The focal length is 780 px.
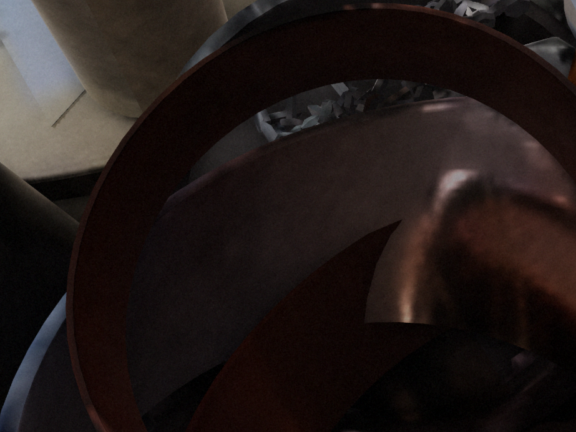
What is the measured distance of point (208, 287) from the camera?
0.16m

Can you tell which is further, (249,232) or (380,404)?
(380,404)

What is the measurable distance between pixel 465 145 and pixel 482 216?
14 mm

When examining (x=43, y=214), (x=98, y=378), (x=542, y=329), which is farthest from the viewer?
(x=43, y=214)

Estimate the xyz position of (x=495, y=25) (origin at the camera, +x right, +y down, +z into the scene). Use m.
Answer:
(0.053, -0.048, 0.195)

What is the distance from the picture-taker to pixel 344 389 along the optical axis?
16.6 centimetres

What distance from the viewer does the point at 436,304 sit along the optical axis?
0.517 ft

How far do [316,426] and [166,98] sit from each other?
2.99 inches

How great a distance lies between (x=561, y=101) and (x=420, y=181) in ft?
0.12

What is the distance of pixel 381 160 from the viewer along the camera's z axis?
155 mm

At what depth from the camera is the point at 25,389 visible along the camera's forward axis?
0.12m

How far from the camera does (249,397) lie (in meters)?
0.15

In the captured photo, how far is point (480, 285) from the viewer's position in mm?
152

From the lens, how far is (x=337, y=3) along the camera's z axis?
7.70 inches

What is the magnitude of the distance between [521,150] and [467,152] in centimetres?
1.0

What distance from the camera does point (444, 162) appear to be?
151 mm

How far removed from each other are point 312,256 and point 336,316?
0.044ft

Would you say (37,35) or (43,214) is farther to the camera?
(37,35)

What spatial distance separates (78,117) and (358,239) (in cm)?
10.1

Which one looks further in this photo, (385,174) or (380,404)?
(380,404)

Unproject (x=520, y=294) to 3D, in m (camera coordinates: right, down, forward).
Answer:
(0.044, 0.015, 0.147)

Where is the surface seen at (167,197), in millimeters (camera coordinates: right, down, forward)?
(-23, -3, 147)

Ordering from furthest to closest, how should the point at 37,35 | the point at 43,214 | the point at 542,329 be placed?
the point at 37,35, the point at 43,214, the point at 542,329
